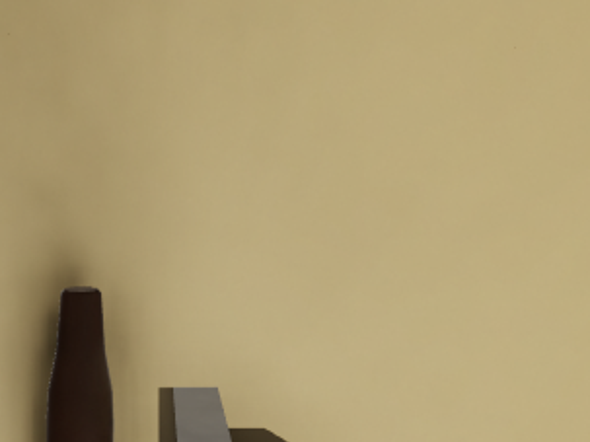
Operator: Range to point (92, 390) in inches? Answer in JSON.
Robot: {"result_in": 4.6}
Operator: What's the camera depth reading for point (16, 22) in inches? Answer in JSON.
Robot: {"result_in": 4.7}
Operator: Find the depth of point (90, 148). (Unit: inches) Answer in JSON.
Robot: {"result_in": 4.8}
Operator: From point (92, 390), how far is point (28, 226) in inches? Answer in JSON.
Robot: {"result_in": 1.0}
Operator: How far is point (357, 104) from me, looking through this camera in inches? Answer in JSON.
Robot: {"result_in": 5.0}
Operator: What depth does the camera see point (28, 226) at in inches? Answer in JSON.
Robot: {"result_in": 4.8}
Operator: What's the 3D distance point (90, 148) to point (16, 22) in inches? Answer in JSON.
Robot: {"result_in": 0.8}
